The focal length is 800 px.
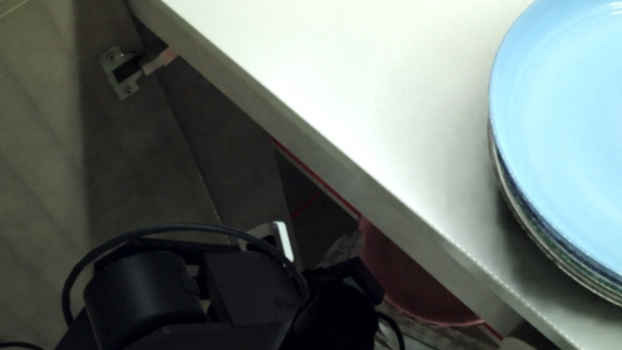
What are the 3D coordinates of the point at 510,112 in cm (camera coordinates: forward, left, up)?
(39.2, -9.8, 3.1)

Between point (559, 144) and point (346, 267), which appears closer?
point (559, 144)

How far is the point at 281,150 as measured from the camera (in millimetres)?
941

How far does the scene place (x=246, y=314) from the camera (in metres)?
0.496

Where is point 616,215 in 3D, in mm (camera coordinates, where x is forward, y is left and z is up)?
(368, -140, -19)

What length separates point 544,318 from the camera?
38.1 cm

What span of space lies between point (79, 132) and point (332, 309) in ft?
0.884

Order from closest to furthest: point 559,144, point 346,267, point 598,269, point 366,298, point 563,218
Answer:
point 598,269, point 563,218, point 559,144, point 366,298, point 346,267

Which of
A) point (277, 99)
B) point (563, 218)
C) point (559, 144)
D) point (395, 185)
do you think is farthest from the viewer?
point (277, 99)

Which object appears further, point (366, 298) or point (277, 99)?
point (366, 298)

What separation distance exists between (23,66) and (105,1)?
0.079 metres

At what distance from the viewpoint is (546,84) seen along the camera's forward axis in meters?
0.409

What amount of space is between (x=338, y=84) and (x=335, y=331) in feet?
0.772

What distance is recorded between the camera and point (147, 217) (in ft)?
2.810

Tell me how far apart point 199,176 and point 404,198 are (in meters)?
0.481

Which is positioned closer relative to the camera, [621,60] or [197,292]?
[621,60]

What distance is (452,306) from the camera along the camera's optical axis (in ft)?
2.699

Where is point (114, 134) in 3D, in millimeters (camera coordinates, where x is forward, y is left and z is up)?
(729, 179, 37)

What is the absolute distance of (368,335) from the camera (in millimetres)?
629

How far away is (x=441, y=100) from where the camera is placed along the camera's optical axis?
447 mm

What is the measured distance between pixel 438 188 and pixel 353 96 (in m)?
0.075

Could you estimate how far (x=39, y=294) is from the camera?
823 mm
